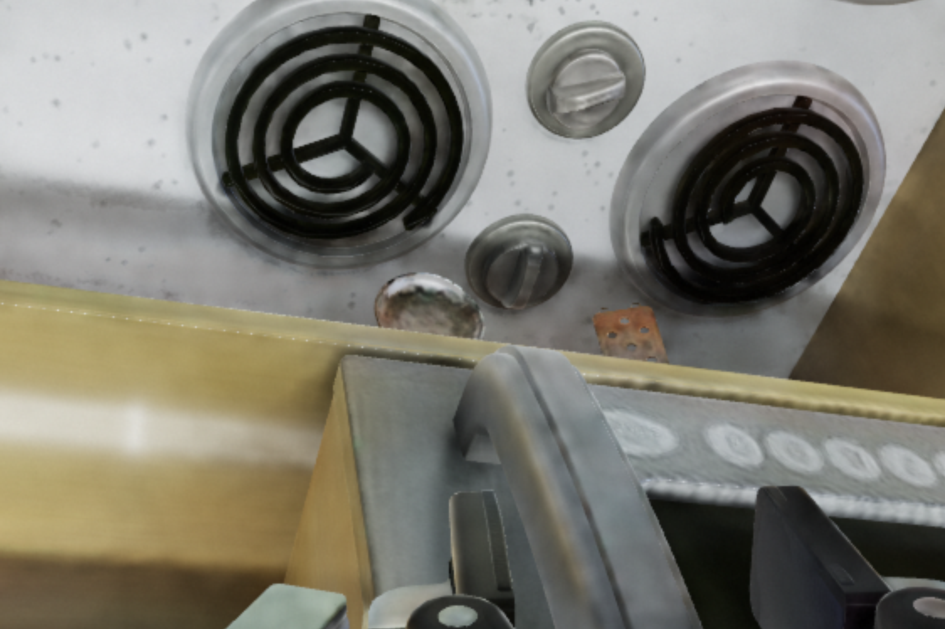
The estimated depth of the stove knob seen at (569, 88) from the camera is 46.9 centimetres.
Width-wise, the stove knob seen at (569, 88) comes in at 3.4 centimetres.
